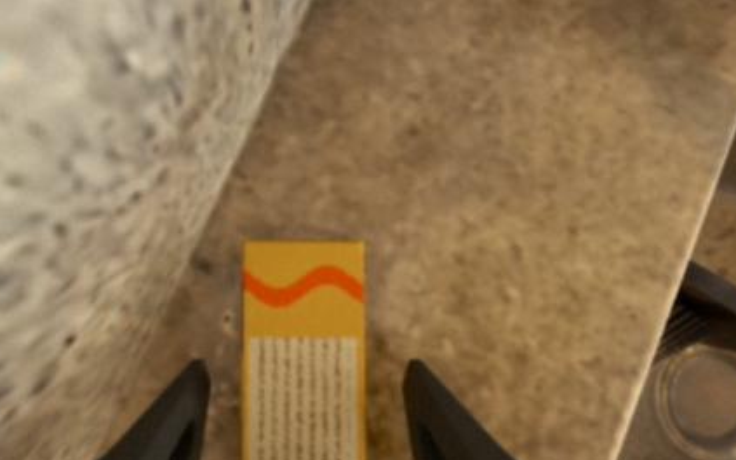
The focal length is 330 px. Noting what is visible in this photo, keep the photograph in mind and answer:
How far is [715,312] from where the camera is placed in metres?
0.224

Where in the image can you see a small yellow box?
(291,432)

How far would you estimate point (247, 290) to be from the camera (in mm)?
79

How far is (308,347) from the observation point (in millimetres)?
80

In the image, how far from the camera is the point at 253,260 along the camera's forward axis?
80 millimetres

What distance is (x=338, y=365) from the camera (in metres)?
0.081

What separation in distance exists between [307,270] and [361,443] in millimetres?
45

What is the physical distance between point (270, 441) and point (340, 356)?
0.027m

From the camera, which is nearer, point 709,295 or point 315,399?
point 315,399

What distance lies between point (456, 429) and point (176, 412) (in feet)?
0.200

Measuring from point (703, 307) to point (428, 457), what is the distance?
220mm

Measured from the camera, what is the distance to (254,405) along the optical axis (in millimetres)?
75

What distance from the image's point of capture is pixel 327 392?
0.260 feet

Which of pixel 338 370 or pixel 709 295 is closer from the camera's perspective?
pixel 338 370

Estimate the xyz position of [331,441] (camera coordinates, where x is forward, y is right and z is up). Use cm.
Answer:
(7.8, -1.1, -5.2)

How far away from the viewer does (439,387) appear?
83mm

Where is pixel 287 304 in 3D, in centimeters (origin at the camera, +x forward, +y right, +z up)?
(8.0, -2.2, -1.8)
